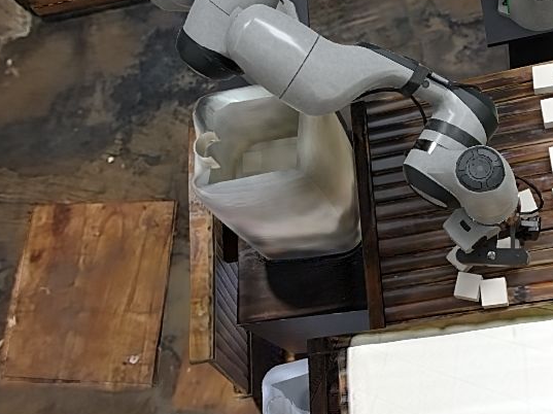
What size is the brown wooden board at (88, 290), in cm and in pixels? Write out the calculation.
Actual size ~ 57.2 cm
Edges: (79, 379), (99, 200)
Size in pixels = sqrt((99 - 79)**2 + (379 - 200)**2) = 180 px
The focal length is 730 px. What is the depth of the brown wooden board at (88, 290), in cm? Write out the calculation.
Depth = focal length * actual size / size in pixels = 730 * 57.2 / 180 = 232.0 cm
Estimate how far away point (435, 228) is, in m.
1.450
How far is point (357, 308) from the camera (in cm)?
163.2
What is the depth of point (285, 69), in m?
1.027
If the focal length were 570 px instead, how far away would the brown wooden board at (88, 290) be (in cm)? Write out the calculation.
Depth = focal length * actual size / size in pixels = 570 * 57.2 / 180 = 181.1 cm
